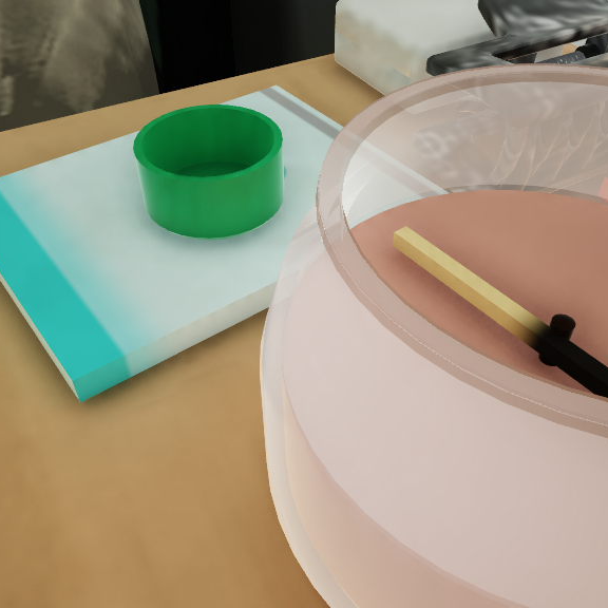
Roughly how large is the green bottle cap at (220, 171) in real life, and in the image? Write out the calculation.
Actual span ≈ 2.9 cm
Endpoints: (138, 175), (283, 169)
Span in pixels = sqrt((283 - 138)^2 + (175 - 169)^2) = 145 px
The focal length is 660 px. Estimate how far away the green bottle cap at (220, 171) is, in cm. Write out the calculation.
Depth = focal length * actual span / span in pixels = 660 * 2.9 / 145 = 13.2 cm
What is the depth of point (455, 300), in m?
0.084
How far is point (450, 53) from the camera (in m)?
0.151
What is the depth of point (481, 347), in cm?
7.9
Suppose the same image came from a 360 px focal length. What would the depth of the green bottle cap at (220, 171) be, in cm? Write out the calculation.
Depth = focal length * actual span / span in pixels = 360 * 2.9 / 145 = 7.2 cm
